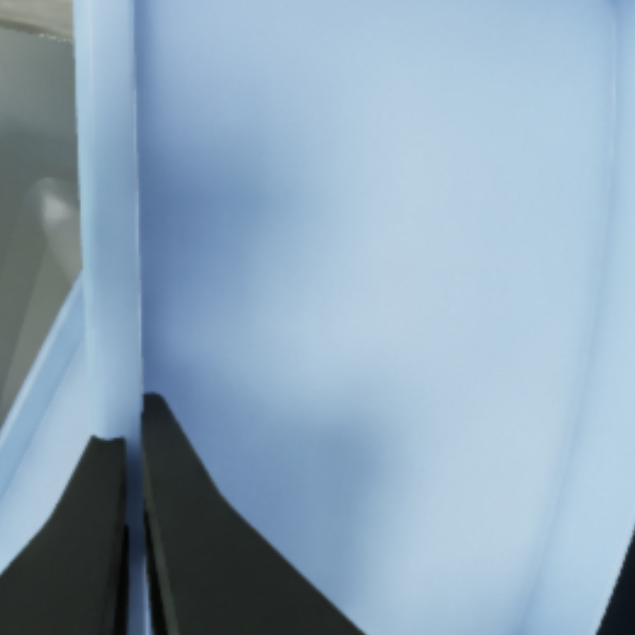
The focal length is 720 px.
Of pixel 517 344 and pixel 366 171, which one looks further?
pixel 517 344

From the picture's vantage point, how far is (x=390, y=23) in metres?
0.144

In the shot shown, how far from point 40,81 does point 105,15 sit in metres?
0.277

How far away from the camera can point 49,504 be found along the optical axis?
0.485 meters

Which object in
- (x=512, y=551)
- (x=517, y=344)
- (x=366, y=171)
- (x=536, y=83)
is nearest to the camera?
(x=366, y=171)

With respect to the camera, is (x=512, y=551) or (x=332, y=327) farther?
(x=512, y=551)

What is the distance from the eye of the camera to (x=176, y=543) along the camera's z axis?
0.067 meters

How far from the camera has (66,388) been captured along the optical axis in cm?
49.4

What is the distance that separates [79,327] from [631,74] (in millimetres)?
400

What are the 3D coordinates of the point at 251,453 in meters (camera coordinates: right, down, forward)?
(-0.013, 0.029, 0.151)

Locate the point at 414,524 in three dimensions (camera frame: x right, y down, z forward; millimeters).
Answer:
(29, 58, 199)

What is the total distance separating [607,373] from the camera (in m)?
0.235

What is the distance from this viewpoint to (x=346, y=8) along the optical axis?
0.447 feet

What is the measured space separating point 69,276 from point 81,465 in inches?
18.25

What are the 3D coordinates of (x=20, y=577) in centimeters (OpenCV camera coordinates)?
(-2.7, 2.6, 6.2)

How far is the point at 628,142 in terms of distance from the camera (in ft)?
0.697

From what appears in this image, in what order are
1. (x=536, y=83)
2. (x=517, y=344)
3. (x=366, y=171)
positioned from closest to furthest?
(x=366, y=171), (x=536, y=83), (x=517, y=344)

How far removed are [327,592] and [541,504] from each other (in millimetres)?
102

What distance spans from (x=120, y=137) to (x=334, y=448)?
103mm

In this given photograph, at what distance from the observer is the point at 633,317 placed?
0.741 feet

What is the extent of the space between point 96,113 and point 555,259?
6.35 inches

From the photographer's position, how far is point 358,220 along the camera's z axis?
0.499 ft
